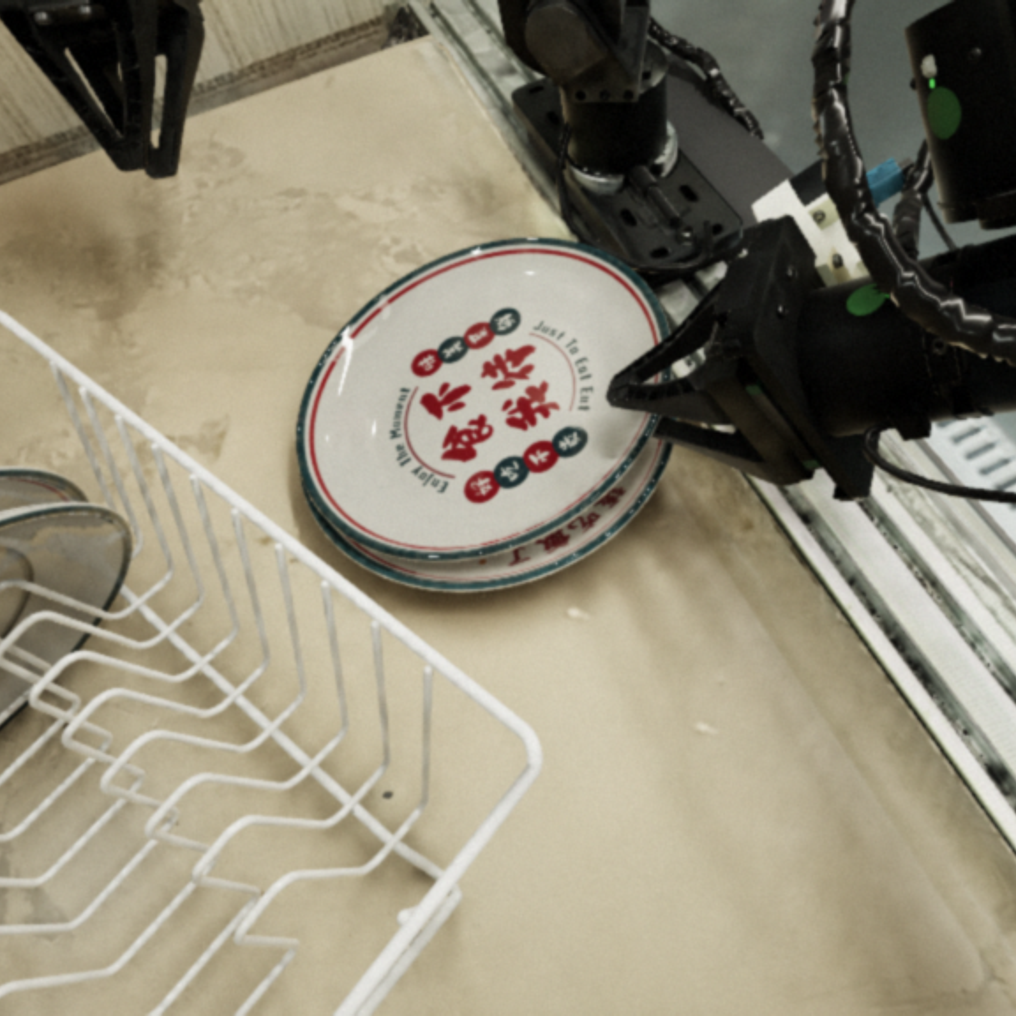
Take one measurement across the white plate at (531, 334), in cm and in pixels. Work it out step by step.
Real span ≈ 19.9 cm
Edge pixels: (306, 489), (663, 311)
Apparent span = √((663 - 306)² + (489 - 311)²) = 399 px
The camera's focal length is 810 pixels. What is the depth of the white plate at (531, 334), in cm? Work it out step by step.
Distance from the camera = focal length · real span / apparent span = 810 · 19.9 / 399 = 40.4 cm
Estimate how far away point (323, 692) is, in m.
0.38
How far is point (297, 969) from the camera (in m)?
0.33
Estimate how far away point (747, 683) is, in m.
0.37
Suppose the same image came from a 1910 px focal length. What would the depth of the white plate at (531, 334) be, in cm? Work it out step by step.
Distance from the camera = focal length · real span / apparent span = 1910 · 19.9 / 399 = 95.3 cm
